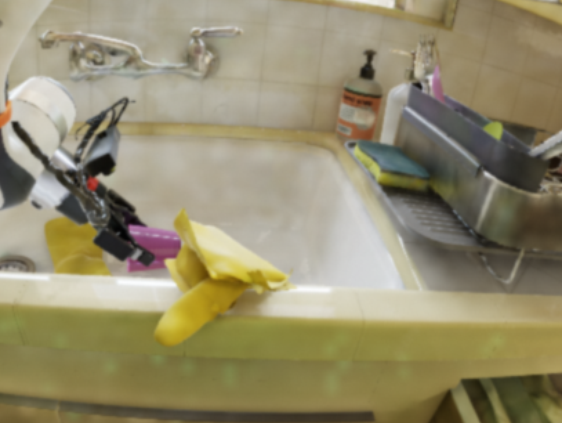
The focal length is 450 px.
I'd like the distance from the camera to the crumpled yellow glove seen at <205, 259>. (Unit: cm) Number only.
33.8
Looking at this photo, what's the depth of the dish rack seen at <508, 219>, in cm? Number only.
42.0
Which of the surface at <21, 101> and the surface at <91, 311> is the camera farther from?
surface at <21, 101>
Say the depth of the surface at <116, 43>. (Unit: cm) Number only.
65.2
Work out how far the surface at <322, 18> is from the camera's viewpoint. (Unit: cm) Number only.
77.5
